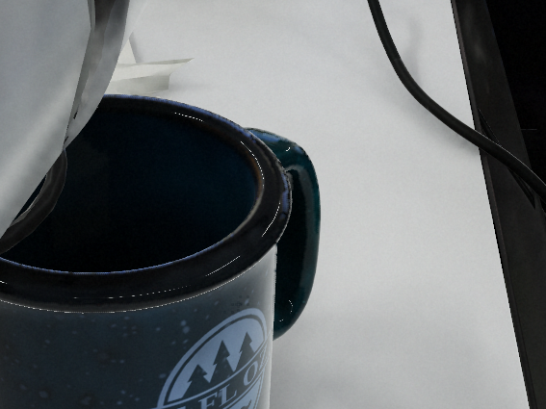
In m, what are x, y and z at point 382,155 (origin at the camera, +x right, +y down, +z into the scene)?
(0.046, -0.020, 0.578)

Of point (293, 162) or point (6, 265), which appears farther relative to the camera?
point (293, 162)

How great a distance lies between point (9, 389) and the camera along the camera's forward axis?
36.1 cm

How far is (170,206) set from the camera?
0.43 metres

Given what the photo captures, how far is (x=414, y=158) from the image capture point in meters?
0.58

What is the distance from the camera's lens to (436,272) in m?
0.51

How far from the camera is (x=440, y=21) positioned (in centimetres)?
69.0

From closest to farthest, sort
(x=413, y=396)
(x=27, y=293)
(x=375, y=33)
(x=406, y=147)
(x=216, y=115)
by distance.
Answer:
(x=27, y=293), (x=216, y=115), (x=413, y=396), (x=406, y=147), (x=375, y=33)

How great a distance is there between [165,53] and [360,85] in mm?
95

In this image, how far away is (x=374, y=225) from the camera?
53.3 centimetres

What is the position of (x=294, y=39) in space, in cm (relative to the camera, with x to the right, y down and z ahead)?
(1.0, -7.9, 66.8)

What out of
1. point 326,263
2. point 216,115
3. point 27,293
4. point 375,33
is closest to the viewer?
point 27,293

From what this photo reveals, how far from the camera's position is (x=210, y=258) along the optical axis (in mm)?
347

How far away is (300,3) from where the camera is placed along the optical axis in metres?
0.70

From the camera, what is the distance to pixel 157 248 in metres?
0.44

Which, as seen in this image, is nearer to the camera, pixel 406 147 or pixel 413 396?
pixel 413 396

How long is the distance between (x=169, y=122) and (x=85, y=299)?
0.09m

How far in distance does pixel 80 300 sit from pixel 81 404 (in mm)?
36

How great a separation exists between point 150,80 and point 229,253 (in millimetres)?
278

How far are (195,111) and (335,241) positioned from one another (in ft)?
0.43

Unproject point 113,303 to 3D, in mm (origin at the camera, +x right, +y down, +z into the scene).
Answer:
(-39, 24, 336)

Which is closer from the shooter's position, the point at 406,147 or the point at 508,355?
the point at 508,355

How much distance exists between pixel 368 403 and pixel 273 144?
0.09 metres
